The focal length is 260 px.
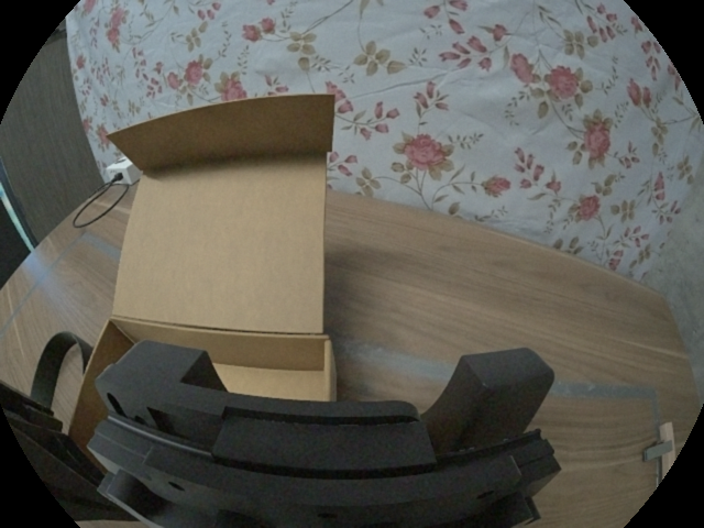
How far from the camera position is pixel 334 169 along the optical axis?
0.413 metres

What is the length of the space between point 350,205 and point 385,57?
0.229m

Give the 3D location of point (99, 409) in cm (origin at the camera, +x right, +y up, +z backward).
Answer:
(-20.7, -12.0, -11.7)

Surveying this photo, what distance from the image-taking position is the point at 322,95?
141mm

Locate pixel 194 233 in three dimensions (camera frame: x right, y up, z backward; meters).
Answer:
(-0.123, 0.024, -0.177)

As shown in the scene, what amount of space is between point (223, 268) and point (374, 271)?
17.3 cm

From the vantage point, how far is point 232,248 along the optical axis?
17.6cm

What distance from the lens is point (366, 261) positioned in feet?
1.017

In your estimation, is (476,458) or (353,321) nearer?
(476,458)

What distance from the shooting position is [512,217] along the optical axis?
37.5cm

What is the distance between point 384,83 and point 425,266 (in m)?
0.257

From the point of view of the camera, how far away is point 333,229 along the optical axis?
0.352 m

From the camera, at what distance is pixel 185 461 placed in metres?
0.021

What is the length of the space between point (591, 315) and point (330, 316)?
0.358 metres

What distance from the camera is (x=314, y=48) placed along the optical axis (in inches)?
11.02

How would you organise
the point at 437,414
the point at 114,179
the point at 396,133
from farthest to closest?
the point at 114,179, the point at 396,133, the point at 437,414

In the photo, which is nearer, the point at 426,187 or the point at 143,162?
the point at 143,162
